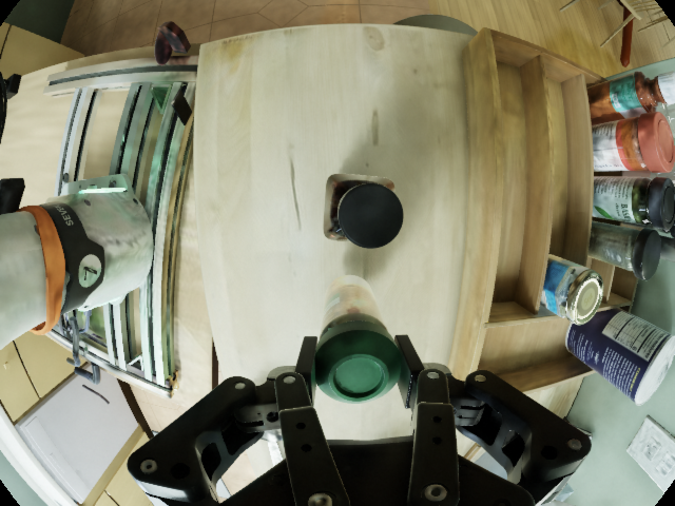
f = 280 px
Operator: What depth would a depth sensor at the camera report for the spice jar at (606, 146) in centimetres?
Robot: 16.8
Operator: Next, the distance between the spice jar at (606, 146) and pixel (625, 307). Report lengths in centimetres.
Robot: 21.7
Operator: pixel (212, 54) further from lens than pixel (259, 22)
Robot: no
